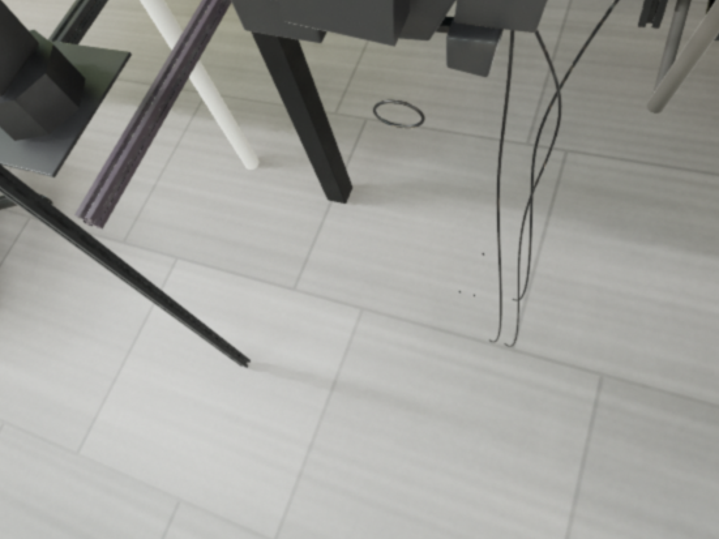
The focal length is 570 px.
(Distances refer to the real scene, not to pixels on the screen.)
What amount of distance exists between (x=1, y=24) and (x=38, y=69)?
0.045 meters

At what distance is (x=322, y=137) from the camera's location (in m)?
1.159

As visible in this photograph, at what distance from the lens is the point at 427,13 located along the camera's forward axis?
344 millimetres

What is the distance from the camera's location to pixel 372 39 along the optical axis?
0.337 m

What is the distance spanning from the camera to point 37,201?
66.2 centimetres

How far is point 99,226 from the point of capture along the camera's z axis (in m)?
0.535

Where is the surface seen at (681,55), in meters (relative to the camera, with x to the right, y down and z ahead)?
(0.275, -0.183, 0.492)

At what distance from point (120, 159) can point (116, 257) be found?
288 millimetres

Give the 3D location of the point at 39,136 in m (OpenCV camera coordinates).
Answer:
(-0.323, -0.135, 0.572)

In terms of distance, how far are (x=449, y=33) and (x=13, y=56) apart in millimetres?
430

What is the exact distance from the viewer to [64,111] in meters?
0.569

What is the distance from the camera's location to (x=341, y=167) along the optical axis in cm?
128.4

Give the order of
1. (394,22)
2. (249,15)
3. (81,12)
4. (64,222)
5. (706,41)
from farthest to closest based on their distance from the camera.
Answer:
(64,222), (81,12), (706,41), (249,15), (394,22)

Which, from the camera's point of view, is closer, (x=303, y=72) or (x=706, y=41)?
(x=706, y=41)

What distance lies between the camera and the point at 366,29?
33.1 cm

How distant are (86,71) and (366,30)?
0.404 metres

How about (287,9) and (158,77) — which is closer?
(287,9)

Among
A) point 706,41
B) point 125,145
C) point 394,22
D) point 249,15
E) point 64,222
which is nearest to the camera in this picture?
point 394,22

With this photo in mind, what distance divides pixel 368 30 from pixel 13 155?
0.425 metres

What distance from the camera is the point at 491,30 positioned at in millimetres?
338

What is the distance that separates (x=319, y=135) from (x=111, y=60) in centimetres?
57.1

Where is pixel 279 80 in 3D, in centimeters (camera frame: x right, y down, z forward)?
(-14.2, -33.7, 101.7)

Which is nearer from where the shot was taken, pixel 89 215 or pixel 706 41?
pixel 706 41
